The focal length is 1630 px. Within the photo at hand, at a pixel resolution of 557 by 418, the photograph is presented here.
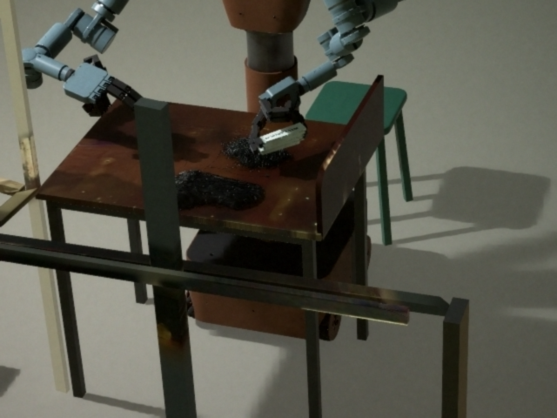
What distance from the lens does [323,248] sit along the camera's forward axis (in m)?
5.001

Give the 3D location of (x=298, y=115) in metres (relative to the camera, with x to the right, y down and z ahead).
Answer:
(0.054, -0.260, 4.540)

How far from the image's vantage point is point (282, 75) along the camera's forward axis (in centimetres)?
474.8

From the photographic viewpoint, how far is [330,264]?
16.171 ft

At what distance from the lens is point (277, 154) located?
4550mm

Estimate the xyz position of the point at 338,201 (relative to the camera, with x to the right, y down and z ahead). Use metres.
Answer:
(0.158, -0.020, 4.329)

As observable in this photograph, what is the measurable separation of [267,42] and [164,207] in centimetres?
91.2

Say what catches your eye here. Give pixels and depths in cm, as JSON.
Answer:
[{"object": "dark grey metal rack", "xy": [356, 301], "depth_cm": 383.4}]

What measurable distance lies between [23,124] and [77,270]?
0.543 m

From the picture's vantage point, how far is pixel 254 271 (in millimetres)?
4074

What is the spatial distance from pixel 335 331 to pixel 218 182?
819 millimetres

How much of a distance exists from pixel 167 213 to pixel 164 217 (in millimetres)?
15

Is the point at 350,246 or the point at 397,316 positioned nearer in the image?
the point at 397,316

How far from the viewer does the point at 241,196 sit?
438.1cm

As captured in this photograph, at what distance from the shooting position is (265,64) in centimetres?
473.3

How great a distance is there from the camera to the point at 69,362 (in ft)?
15.751

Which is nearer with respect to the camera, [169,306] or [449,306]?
[449,306]

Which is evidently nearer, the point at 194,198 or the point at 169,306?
the point at 169,306
